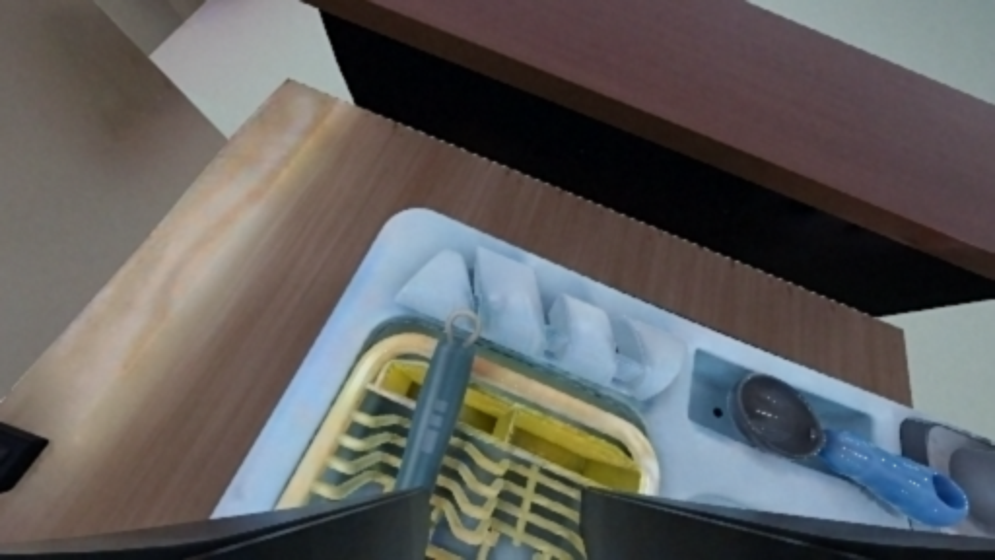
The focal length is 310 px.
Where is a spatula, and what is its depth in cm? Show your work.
Location: (420, 469)
Endpoints: (418, 396), (460, 410)
Apparent size = √((460 − 418)² + (410 − 396)²) = 44 px
True size ≈ 1.5 cm
Depth = focal length × true size / apparent size = 310 × 1.5 / 44 = 10.6 cm
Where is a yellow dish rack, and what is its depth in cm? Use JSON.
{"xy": [554, 448], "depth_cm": 15.7}
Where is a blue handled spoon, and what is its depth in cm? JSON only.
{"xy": [780, 420], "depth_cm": 14.9}
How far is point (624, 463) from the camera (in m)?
0.125
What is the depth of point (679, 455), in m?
0.131
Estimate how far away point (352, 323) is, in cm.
13.0
